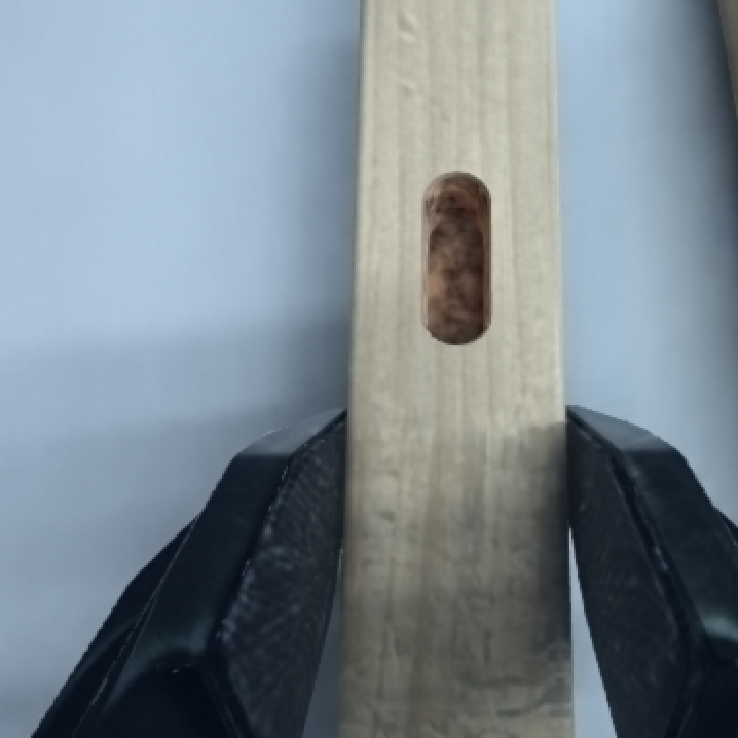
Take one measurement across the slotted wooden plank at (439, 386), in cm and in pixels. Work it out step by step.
True size: about 3.4 cm
Edge pixels: (347, 386), (565, 386)
Size in pixels = 565 - 347 = 218 px
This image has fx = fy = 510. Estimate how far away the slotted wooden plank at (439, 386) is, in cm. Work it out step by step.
Depth = focal length * true size / size in pixels = 510 * 3.4 / 218 = 8.0 cm
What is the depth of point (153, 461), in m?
0.122
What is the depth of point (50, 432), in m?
0.124
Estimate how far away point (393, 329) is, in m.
0.082
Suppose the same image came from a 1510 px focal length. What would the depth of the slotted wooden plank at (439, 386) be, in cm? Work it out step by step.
Depth = focal length * true size / size in pixels = 1510 * 3.4 / 218 = 23.6 cm
